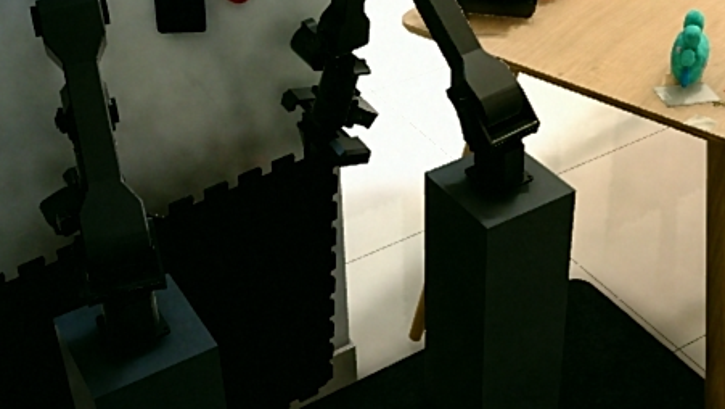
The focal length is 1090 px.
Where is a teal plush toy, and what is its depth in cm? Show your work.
Pixel: (687, 61)
Opposite edges: (681, 82), (703, 14)
Size in pixels = sqrt((703 - 681)^2 + (82 - 14)^2) = 71 px
Physical size ≈ 10.7 cm
Distance from the camera = focal length * physical size / size in pixels = 1090 * 10.7 / 71 = 164.3 cm
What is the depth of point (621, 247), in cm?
252.2
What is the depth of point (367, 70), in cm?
162.8
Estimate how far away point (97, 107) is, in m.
1.184
